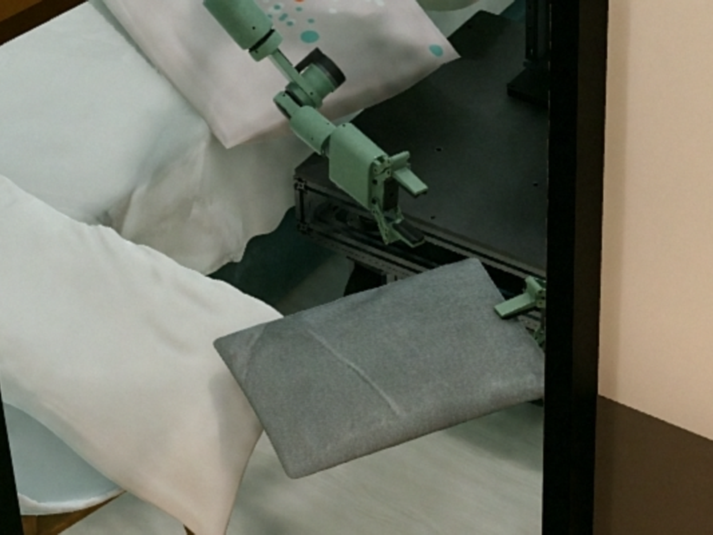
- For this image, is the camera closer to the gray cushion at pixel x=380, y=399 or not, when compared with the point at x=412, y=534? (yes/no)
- yes
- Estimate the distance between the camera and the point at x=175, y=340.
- Roughly 3.54 m from the viewpoint.
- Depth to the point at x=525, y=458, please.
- Around 4.16 m.
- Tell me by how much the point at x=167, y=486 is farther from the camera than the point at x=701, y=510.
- The point at x=167, y=486 sits 1.14 m further back.
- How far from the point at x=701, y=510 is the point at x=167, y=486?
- Best guess: 1.27 m.
